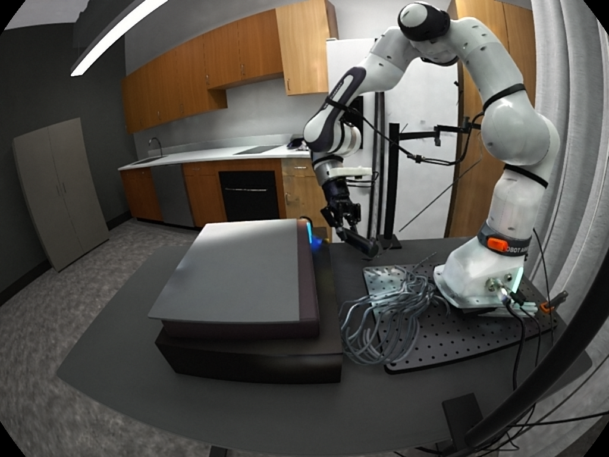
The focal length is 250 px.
Looking through the camera, the black box at pixel (186, 357) is about 0.33 m away.
Comparing the black cylinder at pixel (367, 248) with the spot at (486, 73), the object at greater depth is the black cylinder at pixel (367, 248).
Measured from the camera, the spot at (446, 112) is 1.24 m away.
The scene depth at the grey-topped box at pixel (272, 291) is 0.38 m.
Looking through the camera, the spot at (199, 303) is about 0.35 m away.
